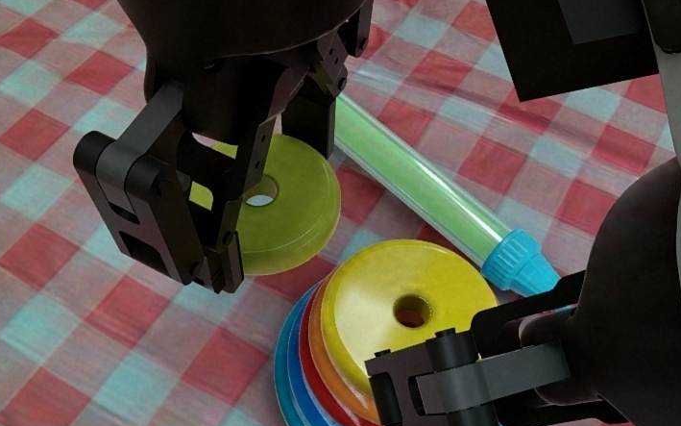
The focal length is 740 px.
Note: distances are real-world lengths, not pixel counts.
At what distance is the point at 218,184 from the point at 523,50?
0.385 ft

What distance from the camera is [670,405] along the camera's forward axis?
0.139 metres

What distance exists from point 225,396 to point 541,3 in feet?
0.898

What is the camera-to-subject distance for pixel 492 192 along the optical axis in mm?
436

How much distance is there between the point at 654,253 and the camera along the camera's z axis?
137 millimetres

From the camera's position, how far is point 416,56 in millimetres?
494

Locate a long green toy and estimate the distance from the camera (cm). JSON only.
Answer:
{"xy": [401, 165], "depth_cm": 40.7}

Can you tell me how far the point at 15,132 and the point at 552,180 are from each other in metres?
0.324

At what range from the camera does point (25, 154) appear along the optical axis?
43.8cm

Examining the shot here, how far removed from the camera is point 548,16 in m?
0.133

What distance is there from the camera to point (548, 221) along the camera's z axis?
42.6cm

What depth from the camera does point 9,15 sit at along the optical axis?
50.4cm

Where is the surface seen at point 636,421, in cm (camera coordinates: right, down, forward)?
(6.1, 4.3, 15.5)

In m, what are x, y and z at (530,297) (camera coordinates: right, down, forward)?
(0.052, 0.023, 0.203)

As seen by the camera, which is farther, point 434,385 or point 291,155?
point 291,155

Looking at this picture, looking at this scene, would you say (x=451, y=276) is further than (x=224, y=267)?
Yes

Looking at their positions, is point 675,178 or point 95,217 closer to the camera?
point 675,178

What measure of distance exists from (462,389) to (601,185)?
306mm
